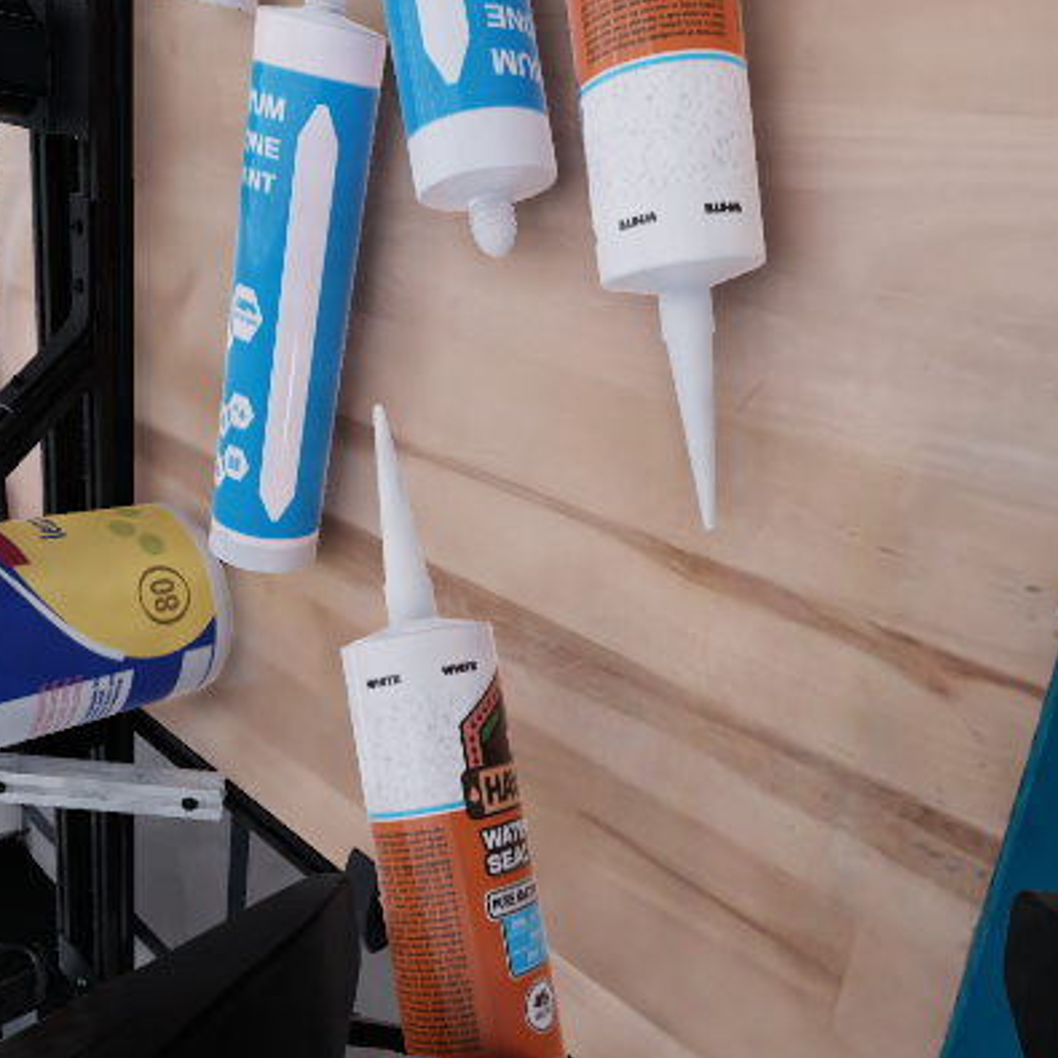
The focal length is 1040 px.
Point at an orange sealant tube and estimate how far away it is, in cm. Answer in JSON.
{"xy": [472, 912], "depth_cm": 30.0}
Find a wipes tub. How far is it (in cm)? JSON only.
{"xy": [62, 652], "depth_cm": 48.4}
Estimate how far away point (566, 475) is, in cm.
38.1
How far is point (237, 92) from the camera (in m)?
0.469
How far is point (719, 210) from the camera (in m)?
0.281
